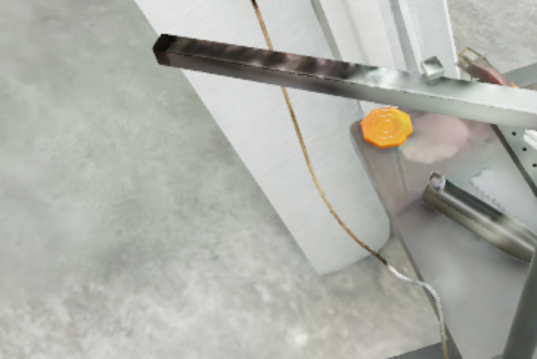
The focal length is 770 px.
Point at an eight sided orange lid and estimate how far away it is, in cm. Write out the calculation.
Location: (385, 127)
Edges: (363, 131), (411, 123)
Apparent size = √((411 − 363)² + (131 − 123)²) = 49 px
Actual size ≈ 6.3 cm
Depth = focal length × actual size / apparent size = 770 × 6.3 / 49 = 99.0 cm
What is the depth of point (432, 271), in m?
0.906
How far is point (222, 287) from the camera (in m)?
1.880
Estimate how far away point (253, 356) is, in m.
1.770
